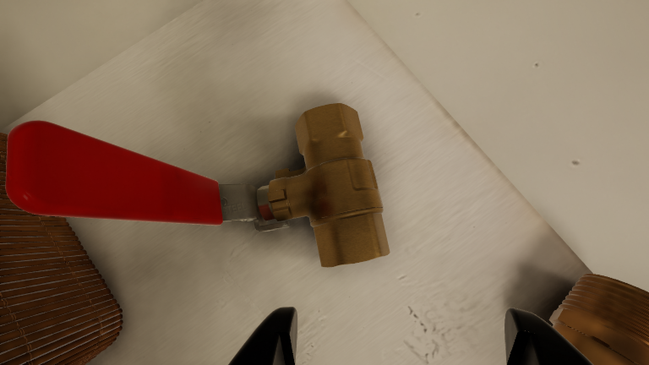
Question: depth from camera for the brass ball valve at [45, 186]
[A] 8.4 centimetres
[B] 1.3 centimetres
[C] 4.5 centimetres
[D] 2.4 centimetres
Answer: C

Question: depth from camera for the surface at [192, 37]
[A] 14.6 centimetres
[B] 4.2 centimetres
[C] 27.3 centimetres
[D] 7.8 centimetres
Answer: A

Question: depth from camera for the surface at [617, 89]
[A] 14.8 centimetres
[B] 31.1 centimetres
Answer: A

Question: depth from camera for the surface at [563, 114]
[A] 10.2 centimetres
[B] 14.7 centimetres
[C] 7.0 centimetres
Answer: B

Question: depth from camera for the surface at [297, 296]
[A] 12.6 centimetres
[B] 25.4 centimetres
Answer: A

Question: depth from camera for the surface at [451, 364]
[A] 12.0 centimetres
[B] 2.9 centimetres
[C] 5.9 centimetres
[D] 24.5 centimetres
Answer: A

